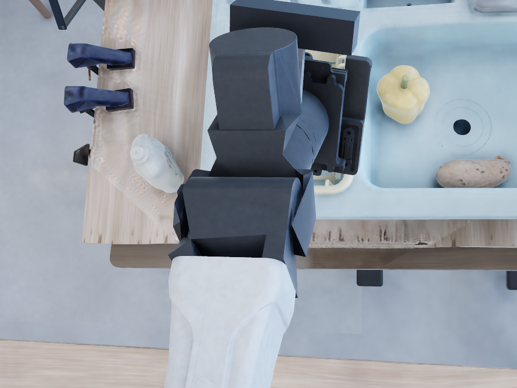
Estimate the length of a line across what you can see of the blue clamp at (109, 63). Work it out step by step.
True size ≈ 7.7 cm
Edge pixels: (67, 60), (134, 66)
Size in pixels = sqrt((134 - 67)^2 + (66 - 60)^2) = 67 px
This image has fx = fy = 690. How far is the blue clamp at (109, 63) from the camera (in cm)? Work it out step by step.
Distance from the camera = focal length * true size / size in pixels = 690 * 7.7 / 67 = 79.3 cm
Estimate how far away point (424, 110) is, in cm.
73.8
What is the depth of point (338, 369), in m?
0.736
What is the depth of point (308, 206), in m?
0.425
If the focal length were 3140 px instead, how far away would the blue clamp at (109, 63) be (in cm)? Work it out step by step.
Distance from the camera = focal length * true size / size in pixels = 3140 * 7.7 / 67 = 360.9 cm
